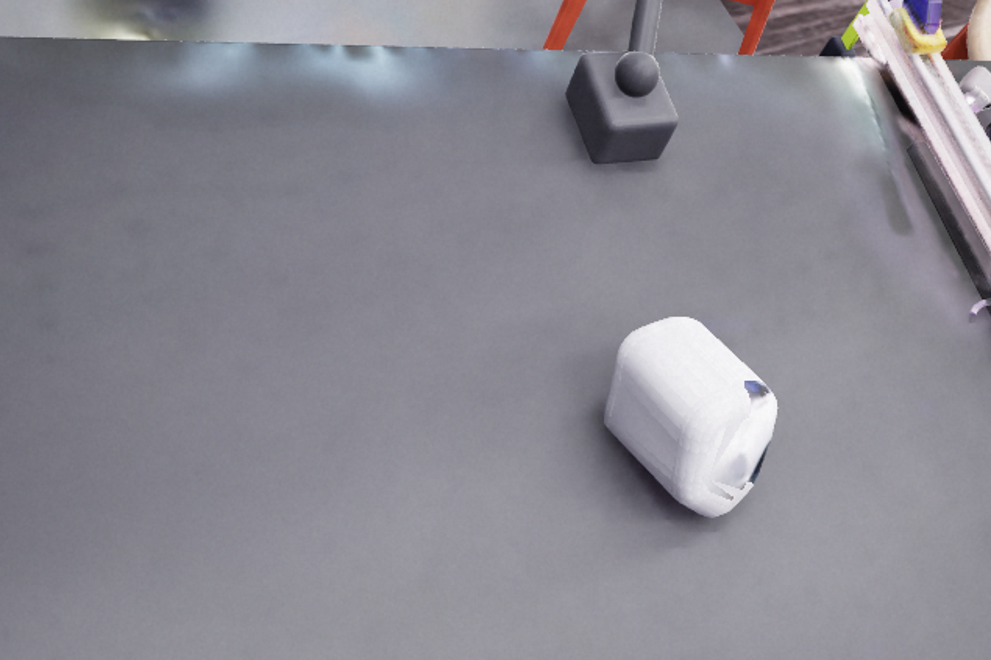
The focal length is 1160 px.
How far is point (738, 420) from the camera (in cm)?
56.9
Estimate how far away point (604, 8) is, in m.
1.935
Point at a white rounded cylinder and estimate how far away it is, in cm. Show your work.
Pixel: (701, 412)
Edge pixels: (622, 343), (756, 478)
Size in pixels = sqrt((756 - 622)^2 + (478 - 343)^2) = 190 px
True size ≈ 9.9 cm
Depth = focal length * true size / size in pixels = 1160 * 9.9 / 190 = 60.4 cm
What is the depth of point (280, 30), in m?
1.715
